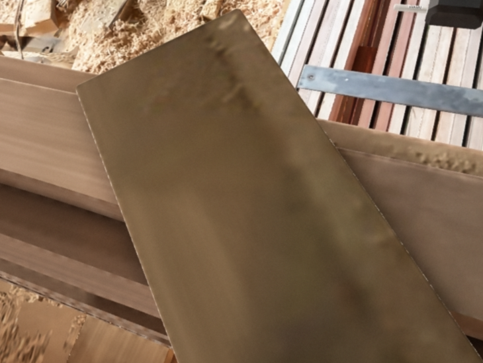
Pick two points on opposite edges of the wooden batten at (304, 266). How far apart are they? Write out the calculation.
Real span ≈ 4.8 cm
Edge pixels: (175, 355), (381, 213)
Span in the image = √((381 - 175)² + (355 - 213)²) = 250 px
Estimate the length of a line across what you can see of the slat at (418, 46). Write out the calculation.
Real span ≈ 3.7 cm
Edge pixels: (408, 44), (435, 50)
Span in the image = √((435 - 408)² + (50 - 44)²) = 28 px
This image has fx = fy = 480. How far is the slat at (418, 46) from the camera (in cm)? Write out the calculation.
Distance = focal length × real span / span in the image = 480 × 3.7 / 28 = 63.4 cm
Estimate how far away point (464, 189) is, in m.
0.11
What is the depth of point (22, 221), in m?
0.15
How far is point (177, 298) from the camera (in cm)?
9.5
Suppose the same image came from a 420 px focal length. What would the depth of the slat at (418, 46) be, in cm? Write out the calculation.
Distance = focal length × real span / span in the image = 420 × 3.7 / 28 = 55.5 cm
